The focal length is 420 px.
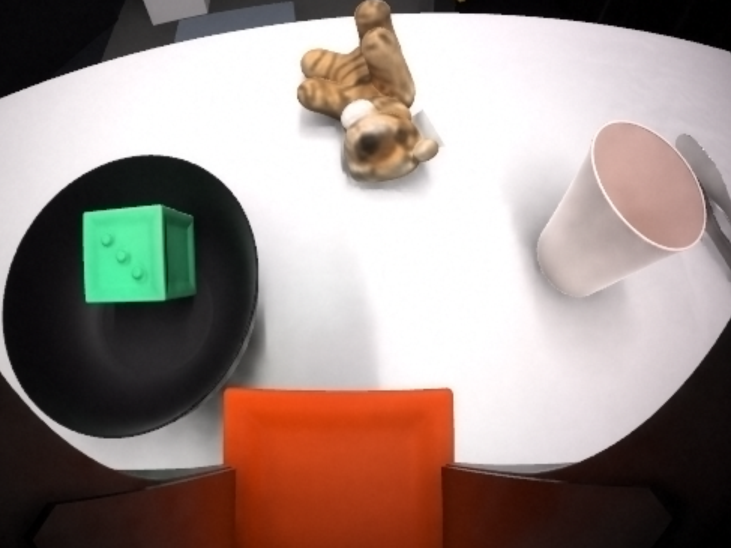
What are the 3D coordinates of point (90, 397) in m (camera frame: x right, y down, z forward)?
(-0.169, 0.080, 0.215)

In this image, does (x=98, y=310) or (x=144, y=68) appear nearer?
(x=98, y=310)

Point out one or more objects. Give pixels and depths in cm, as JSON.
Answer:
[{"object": "brown striped plush toy", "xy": [370, 95], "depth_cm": 28.8}, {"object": "pinkish cup", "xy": [601, 216], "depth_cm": 19.9}, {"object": "orange-red block", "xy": [356, 491], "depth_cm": 8.8}, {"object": "green block", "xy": [119, 266], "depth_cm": 20.9}]

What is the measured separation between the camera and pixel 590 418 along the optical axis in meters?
0.25

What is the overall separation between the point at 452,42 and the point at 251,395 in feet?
1.34

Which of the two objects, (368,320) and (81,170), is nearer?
(368,320)

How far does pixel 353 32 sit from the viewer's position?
1.237 ft

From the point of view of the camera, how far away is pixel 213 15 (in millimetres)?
1434

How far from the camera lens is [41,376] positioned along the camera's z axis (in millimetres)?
195

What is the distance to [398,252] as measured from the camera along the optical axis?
11.41 inches

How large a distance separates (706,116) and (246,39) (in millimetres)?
552

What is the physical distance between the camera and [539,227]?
0.996 ft

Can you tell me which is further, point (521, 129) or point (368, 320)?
point (521, 129)

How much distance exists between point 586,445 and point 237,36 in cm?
47.5

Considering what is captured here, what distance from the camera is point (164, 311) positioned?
0.850 ft

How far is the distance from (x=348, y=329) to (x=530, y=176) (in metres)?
0.19

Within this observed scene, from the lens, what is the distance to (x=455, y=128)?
1.096ft

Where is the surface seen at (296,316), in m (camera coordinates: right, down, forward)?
(-0.045, 0.028, 0.270)
